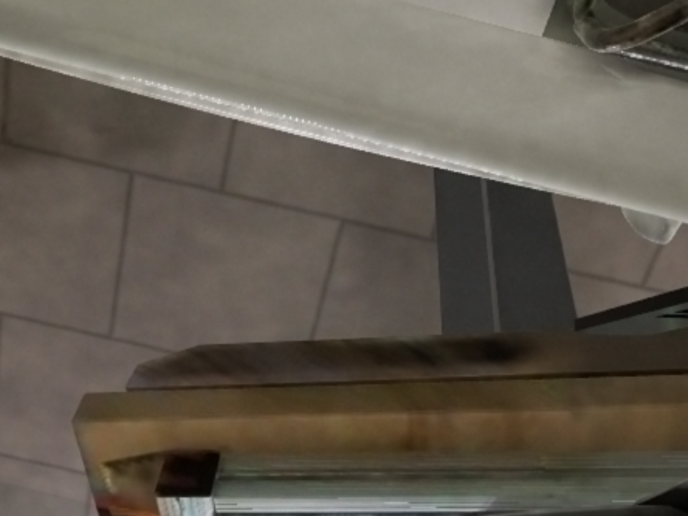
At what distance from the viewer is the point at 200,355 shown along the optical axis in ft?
2.474

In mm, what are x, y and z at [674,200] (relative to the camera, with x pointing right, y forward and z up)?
(117, 371, 21)

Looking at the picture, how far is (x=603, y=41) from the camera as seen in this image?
314 mm

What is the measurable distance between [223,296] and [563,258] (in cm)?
80.6

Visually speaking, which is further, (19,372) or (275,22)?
(19,372)

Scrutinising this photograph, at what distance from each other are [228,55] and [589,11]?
12.2 centimetres

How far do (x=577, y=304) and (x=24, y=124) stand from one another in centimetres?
82.9

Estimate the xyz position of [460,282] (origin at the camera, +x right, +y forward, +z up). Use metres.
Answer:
(0.151, 1.345, -0.031)

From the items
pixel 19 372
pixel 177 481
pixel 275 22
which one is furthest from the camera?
pixel 19 372

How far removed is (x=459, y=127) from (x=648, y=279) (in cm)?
118.3

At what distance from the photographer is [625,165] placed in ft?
1.206

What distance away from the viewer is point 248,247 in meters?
1.493

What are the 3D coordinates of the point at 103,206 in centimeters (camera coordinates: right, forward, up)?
(-35.0, 147.2, 7.4)

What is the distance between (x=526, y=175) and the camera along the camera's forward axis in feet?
1.208

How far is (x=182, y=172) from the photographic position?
4.698 feet

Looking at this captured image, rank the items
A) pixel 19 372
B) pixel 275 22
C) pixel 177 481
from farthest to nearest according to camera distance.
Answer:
pixel 19 372 → pixel 177 481 → pixel 275 22

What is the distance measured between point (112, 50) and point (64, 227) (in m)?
1.190

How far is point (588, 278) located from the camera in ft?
4.867

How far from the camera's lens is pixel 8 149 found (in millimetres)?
1430

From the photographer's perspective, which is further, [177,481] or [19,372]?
[19,372]

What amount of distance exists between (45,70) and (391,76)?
1102mm

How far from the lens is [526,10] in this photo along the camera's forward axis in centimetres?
34.7
